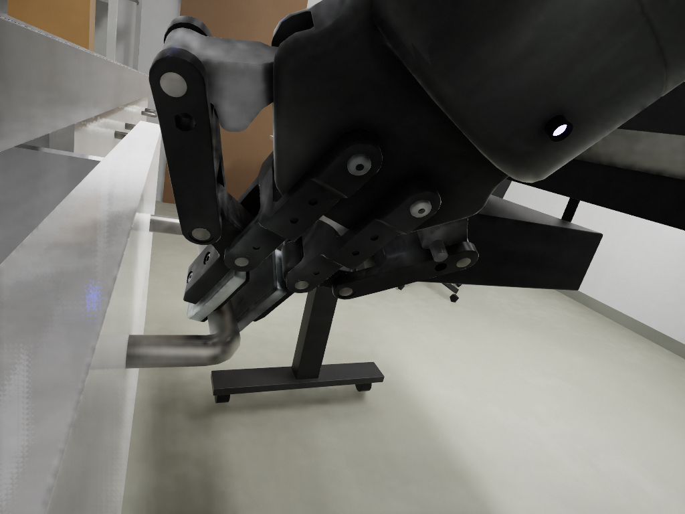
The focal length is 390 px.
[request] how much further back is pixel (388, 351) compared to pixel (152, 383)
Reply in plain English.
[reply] Along the optical axis, pixel (388, 351) lies beyond pixel (152, 383) by 54.6 centimetres.
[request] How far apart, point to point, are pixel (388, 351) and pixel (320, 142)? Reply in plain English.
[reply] The actual distance between pixel (388, 351) and pixel (320, 142) is close to 179.6 centimetres.
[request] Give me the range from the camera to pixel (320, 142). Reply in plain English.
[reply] Pixel (320, 142) lies at roughly 10.5 centimetres from the camera.
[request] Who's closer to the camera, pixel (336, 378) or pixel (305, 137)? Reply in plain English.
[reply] Between pixel (336, 378) and pixel (305, 137), the one more in the foreground is pixel (305, 137).
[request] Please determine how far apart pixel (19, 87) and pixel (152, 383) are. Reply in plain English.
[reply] Pixel (152, 383) lies at a distance from pixel (19, 87) of about 135.0 centimetres.
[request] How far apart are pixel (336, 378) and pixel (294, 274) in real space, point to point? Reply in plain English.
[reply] The distance of pixel (336, 378) from pixel (294, 274) is about 127.0 centimetres.
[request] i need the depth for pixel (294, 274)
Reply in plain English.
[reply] Pixel (294, 274) appears at a camera distance of 14.7 centimetres.
